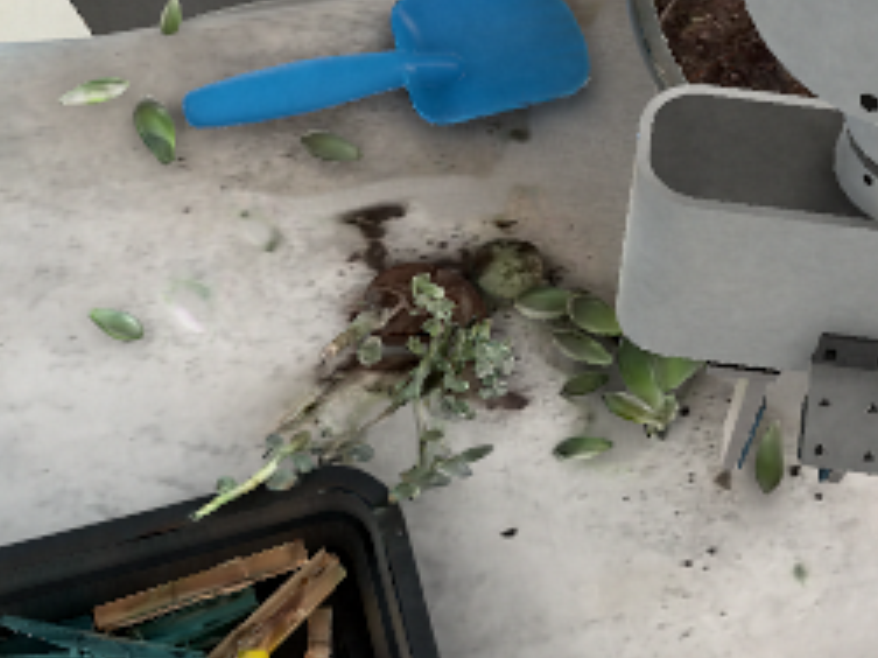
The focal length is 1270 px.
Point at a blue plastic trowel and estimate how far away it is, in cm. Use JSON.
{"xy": [473, 64], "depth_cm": 62.1}
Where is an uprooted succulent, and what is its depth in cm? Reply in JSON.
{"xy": [428, 288], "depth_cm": 48.9}
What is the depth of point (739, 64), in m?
0.532
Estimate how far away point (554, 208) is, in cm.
60.2
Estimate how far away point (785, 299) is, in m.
0.404
